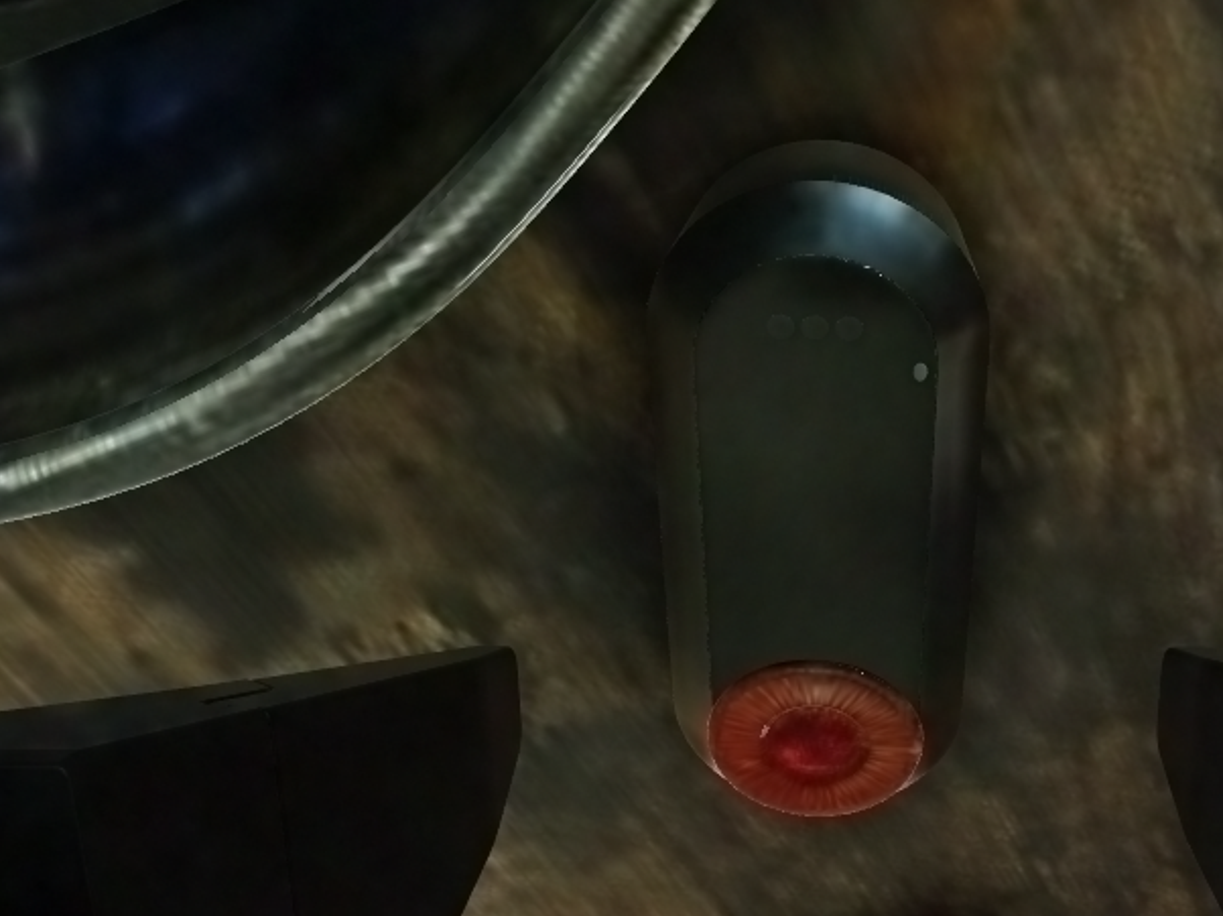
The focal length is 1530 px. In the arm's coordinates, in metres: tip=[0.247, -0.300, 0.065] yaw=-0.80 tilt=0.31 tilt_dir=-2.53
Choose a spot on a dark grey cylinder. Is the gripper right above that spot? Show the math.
Dark grey cylinder: pixel (852, 533)
Spot straight below the gripper: (850, 476)
Gap right in the image ~ 0.000 m
Gap up in the image ~ -0.008 m
Image right, in the arm's axes = (cos(yaw), sin(yaw)) = (cos(-0.80), sin(-0.80)) = (0.697, -0.717)
Image up, in the arm's axes = (-sin(yaw), cos(yaw)) = (0.717, 0.697)
Move = gap right * image right + gap up * image up = 0.000 * (0.697, -0.717) + (-0.008) * (0.717, 0.697) = (-0.006, -0.006) m
Goal = tip + move = (0.247, -0.300) + (-0.006, -0.006) = (0.241, -0.306) m
Length of the move = sqrt((-0.006)**2 + (-0.006)**2) = 0.008 m
Lined up (within 0.02 m)? 0.008 < 0.02, so yes
